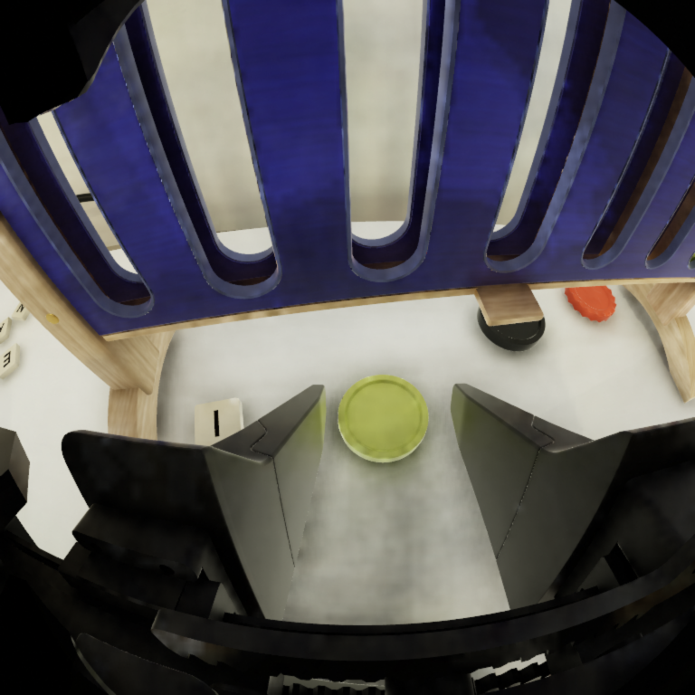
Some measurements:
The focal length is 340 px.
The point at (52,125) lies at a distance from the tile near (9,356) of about 7.0 inches.
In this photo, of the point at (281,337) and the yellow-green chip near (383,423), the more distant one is the point at (281,337).
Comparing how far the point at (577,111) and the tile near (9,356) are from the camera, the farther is the tile near (9,356).
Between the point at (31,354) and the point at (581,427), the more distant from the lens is the point at (31,354).
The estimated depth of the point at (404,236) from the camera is 3.5 inches.
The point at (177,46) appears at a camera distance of 5.2 inches.
